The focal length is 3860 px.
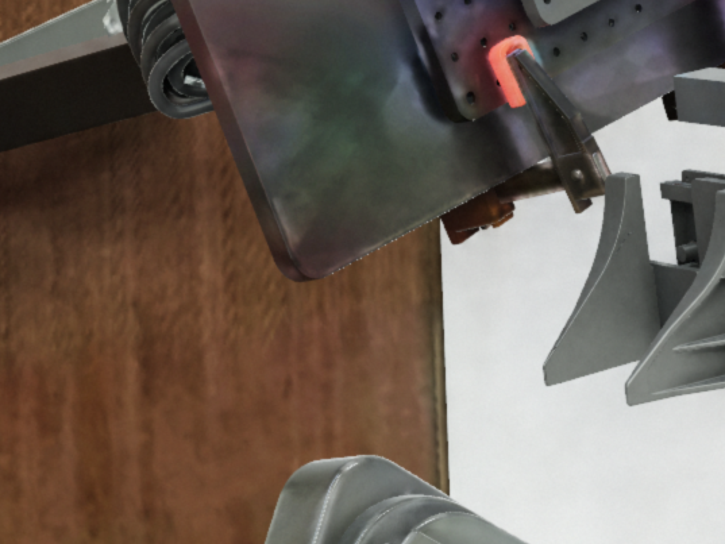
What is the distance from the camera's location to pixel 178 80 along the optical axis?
229.9 centimetres

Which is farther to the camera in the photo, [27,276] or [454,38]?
[27,276]

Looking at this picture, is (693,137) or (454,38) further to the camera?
(693,137)

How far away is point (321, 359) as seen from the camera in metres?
3.167

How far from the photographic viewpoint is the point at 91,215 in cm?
303.2

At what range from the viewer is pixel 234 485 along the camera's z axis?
3.092 m

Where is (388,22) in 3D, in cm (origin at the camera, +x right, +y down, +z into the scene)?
(1.5, -14.3, 220.4)

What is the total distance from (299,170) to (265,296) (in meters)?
0.992

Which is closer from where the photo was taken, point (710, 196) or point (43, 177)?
point (710, 196)

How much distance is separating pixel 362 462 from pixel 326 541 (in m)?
0.051

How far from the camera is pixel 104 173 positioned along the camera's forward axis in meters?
3.046

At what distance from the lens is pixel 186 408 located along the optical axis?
3.070 metres

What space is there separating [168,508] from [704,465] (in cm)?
42.3

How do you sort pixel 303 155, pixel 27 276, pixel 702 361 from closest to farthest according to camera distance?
pixel 702 361 < pixel 303 155 < pixel 27 276

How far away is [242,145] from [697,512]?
3.177ft

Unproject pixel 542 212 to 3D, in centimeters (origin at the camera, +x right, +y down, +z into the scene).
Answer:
(14.7, -4.9, 316.1)

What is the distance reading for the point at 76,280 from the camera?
3015mm

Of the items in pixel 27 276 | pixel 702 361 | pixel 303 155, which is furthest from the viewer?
pixel 27 276

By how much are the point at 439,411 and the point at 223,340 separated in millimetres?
234

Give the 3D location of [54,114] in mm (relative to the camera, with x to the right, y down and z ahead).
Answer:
(-215, -110, 2690)

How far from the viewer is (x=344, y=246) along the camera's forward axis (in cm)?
216.2

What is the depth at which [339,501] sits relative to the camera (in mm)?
2039

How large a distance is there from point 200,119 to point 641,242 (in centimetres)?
107.4
